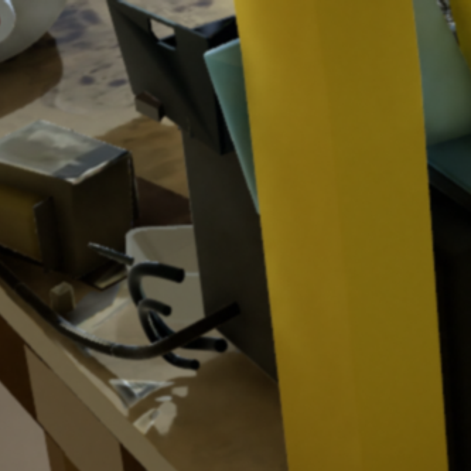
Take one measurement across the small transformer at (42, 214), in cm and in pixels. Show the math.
Physical size: about 6.5 cm
Opposite edges: (25, 262), (75, 131)
Size in pixels = sqrt((75 - 25)^2 + (262 - 131)^2) = 140 px
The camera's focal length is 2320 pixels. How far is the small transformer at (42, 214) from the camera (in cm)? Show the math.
Depth = focal length * physical size / size in pixels = 2320 * 6.5 / 140 = 107.7 cm
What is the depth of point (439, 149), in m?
0.805
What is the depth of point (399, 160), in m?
0.741
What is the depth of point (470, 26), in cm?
78.7
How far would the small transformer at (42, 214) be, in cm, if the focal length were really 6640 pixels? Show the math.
Depth = focal length * physical size / size in pixels = 6640 * 6.5 / 140 = 308.3 cm
